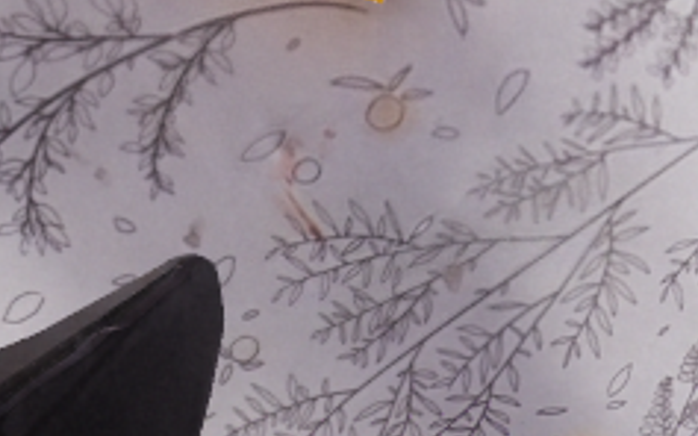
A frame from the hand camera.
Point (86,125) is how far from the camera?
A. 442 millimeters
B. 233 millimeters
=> B
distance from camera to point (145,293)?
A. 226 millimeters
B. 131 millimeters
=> B
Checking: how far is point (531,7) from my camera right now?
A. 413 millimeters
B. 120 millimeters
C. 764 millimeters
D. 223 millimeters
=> D
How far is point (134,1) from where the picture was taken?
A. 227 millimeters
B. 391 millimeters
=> A
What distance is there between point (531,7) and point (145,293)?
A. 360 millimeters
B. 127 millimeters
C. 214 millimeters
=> B
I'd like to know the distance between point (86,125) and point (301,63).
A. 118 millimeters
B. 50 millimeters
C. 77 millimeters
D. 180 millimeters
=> B
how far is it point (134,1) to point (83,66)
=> 18 millimeters.
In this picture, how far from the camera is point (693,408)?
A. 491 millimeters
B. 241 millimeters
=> B
